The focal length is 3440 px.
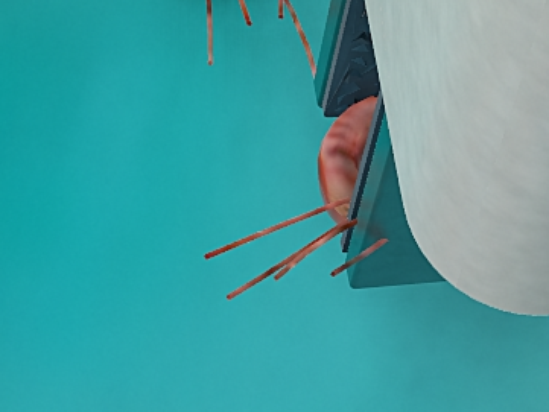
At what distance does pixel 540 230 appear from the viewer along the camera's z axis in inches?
17.35

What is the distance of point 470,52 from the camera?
0.420 m

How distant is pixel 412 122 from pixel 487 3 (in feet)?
0.161

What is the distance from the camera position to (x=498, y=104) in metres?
0.421

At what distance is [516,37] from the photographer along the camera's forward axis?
40.7 centimetres

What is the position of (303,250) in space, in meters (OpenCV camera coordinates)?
(0.005, 0.007, 0.567)

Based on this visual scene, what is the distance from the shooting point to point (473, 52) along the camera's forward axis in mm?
419

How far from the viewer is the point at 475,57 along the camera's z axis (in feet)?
1.375

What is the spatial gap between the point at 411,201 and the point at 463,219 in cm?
1.6

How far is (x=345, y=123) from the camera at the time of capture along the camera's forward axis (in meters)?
0.588

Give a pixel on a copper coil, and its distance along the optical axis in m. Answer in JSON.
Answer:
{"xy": [342, 177], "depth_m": 0.583}

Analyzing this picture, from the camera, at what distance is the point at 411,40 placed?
17.77 inches

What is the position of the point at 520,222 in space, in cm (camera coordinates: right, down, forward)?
(3.2, 0.2, 44.0)
